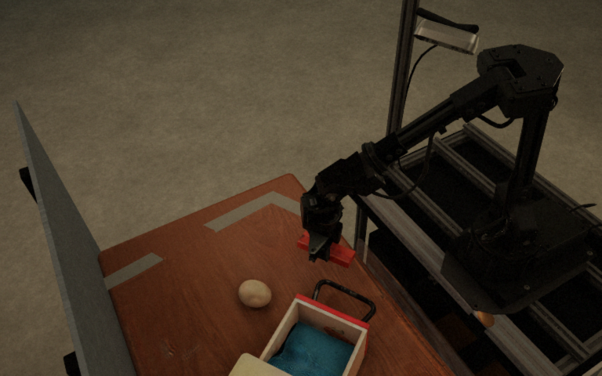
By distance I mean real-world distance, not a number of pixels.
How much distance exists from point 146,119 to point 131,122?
0.219ft

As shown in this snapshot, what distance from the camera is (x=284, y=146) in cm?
207.1

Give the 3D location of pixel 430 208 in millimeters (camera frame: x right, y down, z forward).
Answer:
(247, 40, 929)

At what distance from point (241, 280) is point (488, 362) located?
2.374ft

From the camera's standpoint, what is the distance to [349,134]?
2114 mm

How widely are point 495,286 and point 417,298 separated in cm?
37.4

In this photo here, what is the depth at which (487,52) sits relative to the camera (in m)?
0.578

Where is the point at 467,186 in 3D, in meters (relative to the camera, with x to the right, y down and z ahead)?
(0.348, -0.004, 1.020)

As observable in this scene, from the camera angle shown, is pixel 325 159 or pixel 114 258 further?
pixel 325 159

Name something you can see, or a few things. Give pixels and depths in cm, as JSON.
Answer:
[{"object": "red box", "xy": [342, 253], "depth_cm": 78.0}, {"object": "drawer", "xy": [302, 305], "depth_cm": 70.1}, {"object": "beige egg", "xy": [252, 298], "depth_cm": 77.3}]

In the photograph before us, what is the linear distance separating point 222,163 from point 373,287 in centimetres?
130.8

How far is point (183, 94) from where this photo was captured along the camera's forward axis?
235.4 cm

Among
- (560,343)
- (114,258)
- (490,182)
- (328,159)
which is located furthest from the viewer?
(328,159)

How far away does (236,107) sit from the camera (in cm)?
226.9

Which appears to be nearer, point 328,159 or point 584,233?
point 584,233

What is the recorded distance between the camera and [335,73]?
2438 mm

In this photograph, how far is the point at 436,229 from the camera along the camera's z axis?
94.3cm

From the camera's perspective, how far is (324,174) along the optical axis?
0.647 meters
